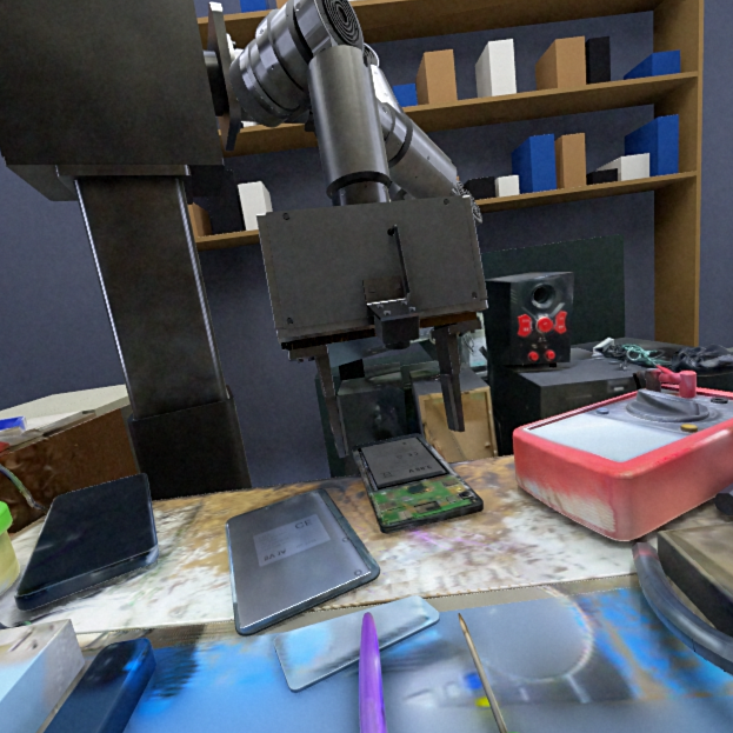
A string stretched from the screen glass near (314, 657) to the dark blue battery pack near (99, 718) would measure 8.1 cm.
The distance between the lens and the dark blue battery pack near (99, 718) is 14.5 cm.
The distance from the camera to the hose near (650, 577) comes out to 16.9 cm.
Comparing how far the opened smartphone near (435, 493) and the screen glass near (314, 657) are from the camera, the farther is the opened smartphone.
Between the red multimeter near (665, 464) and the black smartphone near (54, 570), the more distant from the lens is the black smartphone.
